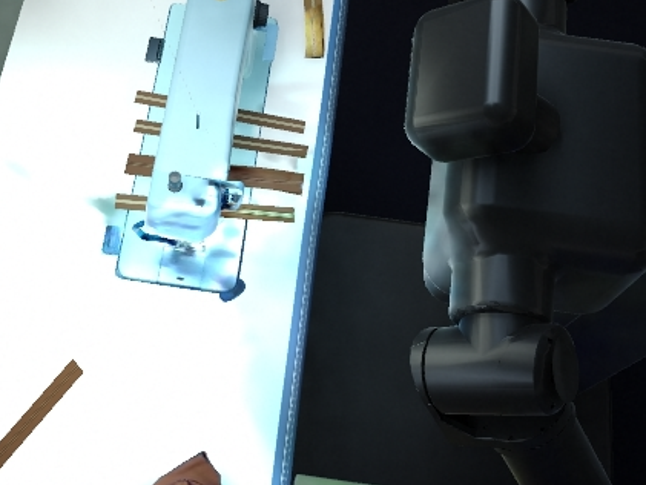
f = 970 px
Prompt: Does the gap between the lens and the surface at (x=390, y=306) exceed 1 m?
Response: yes

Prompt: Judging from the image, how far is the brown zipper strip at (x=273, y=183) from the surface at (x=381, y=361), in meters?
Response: 0.52

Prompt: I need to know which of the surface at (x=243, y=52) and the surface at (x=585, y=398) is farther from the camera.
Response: surface at (x=585, y=398)

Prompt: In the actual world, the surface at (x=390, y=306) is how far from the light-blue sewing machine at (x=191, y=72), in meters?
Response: 0.76

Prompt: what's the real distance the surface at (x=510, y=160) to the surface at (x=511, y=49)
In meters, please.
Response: 0.13

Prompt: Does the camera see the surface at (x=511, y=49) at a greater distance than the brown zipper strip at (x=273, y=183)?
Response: no

